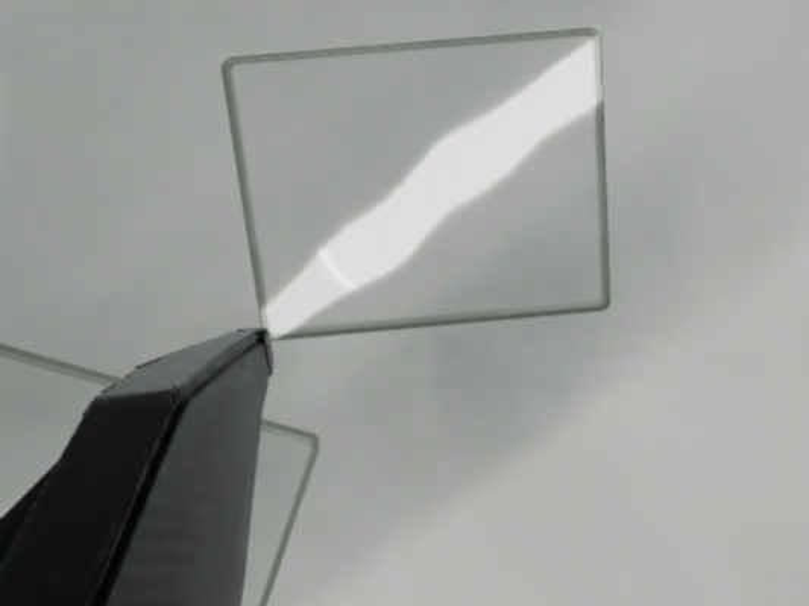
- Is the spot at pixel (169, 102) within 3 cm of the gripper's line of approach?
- no
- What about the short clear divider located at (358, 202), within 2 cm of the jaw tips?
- no
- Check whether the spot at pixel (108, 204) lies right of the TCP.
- no
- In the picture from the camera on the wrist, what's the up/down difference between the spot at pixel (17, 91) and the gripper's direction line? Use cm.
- 1.3 cm up
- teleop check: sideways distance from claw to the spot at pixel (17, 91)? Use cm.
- 7.0 cm left
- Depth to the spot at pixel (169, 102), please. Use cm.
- 13.8 cm
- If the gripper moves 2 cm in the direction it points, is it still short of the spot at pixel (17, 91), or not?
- yes
